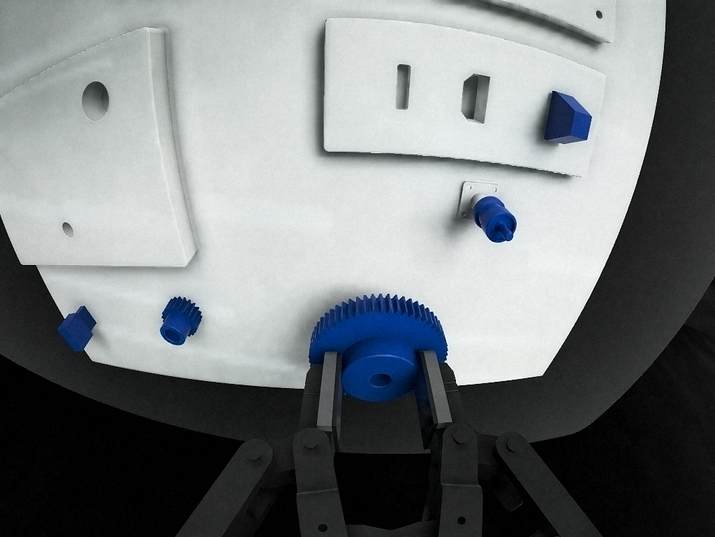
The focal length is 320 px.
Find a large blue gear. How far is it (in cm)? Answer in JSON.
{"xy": [379, 348], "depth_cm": 12.1}
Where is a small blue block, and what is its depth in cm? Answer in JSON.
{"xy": [561, 125], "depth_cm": 9.2}
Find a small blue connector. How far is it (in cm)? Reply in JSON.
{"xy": [495, 214], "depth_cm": 10.6}
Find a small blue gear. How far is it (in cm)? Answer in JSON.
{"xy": [187, 321], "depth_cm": 15.4}
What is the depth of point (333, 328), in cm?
12.4
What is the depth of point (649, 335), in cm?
21.3
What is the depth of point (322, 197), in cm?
12.9
